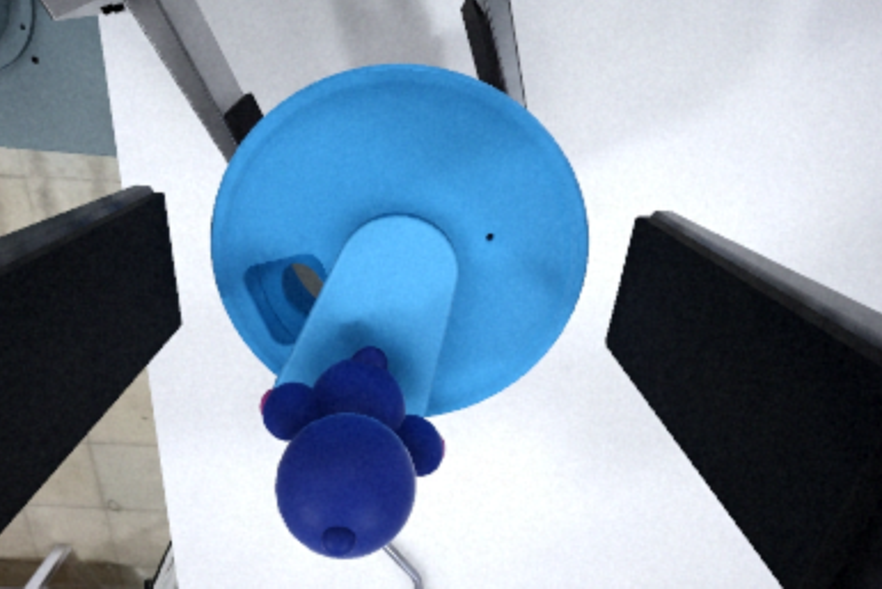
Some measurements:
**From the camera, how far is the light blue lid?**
95 millimetres

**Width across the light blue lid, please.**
76 millimetres

